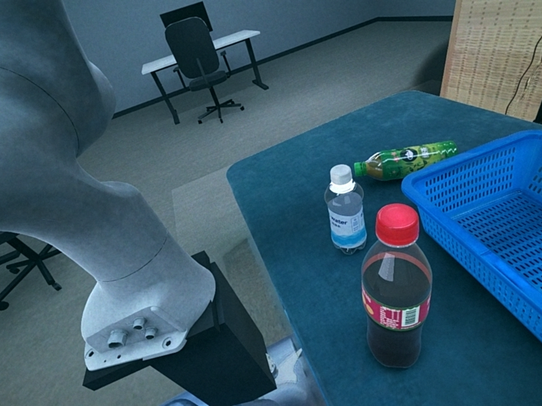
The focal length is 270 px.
the clear water bottle near x=350, y=235–the soda bottle near x=405, y=307 distance:
212 mm
pixel x=172, y=249 range from camera:
402 mm
camera depth of the soda bottle near x=405, y=307:
228 mm
